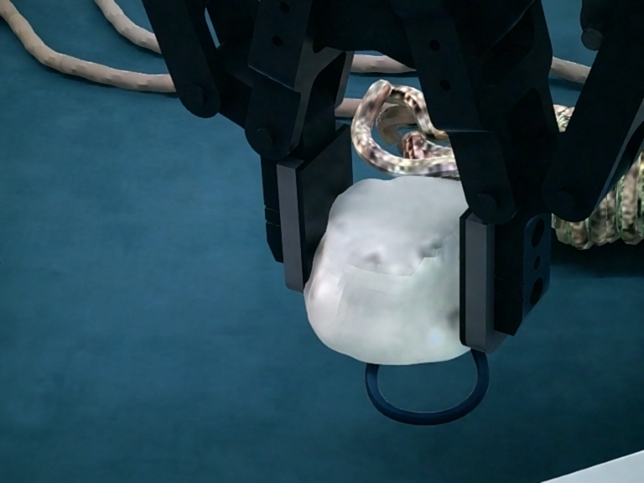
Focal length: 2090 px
Q: Depth estimate for the spot at (578, 278), please.
A: Approximately 0.587 m
Q: Camera-wise, the spot at (551, 5) or the spot at (147, 461), which is closer?
A: The spot at (147, 461)
Q: From where this photo was taken, how far away is the spot at (633, 41)?
A: Approximately 0.403 m
Q: Farther one, the spot at (460, 95) or the spot at (334, 387)?
A: The spot at (334, 387)
